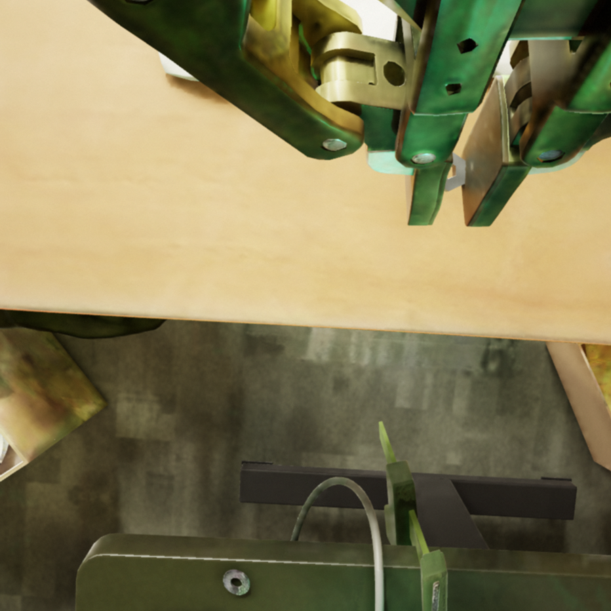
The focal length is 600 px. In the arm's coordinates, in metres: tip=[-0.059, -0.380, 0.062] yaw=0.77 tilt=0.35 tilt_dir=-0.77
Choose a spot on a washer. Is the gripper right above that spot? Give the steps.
Washer: pixel (231, 574)
Spot straight below the gripper: (415, 207)
Offset right in the picture: about -0.089 m
Offset up in the picture: about -0.188 m
Picture right, in the arm's axes = (cos(yaw), sin(yaw)) = (cos(0.77), sin(0.77)) = (0.718, 0.696)
Picture up, in the arm's axes = (-sin(yaw), cos(yaw)) = (-0.696, 0.718)
Move = offset right * picture right + offset up * picture up = -0.089 * (0.718, 0.696) + (-0.188) * (-0.696, 0.718) = (0.067, -0.197) m
Target = tip + move = (-0.059, -0.380) + (0.067, -0.197) = (0.008, -0.577) m
Length of the move = sqrt(0.067^2 + (-0.197)^2) = 0.208 m
Lined up (within 0.02 m)? 0.208 >= 0.02, so no
